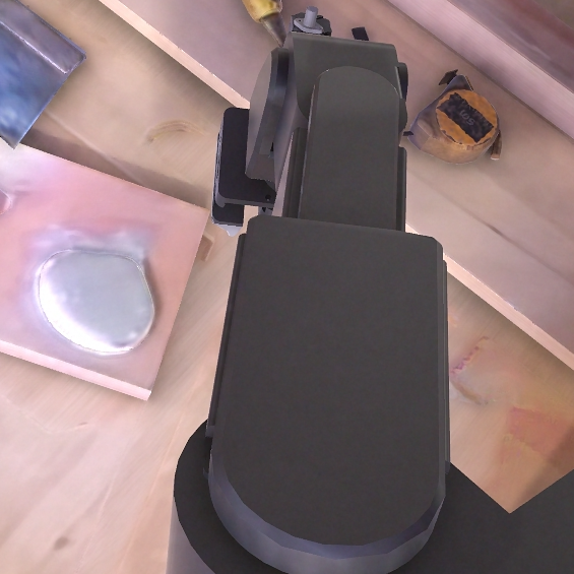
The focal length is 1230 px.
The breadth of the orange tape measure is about 2.6 in.
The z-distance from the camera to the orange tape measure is 35.9 in.
